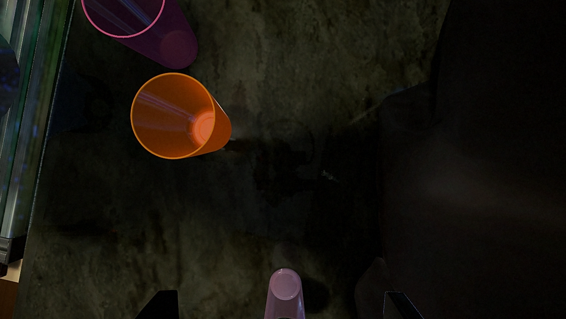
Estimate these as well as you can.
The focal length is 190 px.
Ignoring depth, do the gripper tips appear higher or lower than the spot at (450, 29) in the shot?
lower
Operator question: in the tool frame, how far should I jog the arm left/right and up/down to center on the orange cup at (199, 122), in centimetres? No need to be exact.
11 centimetres left, 10 centimetres up
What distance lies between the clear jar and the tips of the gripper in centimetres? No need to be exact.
15 centimetres
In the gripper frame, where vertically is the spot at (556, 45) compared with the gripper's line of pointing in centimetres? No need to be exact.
16 centimetres up
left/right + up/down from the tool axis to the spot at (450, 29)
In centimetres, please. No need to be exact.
18 centimetres right, 19 centimetres up
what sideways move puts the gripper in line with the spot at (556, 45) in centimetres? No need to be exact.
25 centimetres right
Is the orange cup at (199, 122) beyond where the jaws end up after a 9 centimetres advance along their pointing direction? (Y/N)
Y
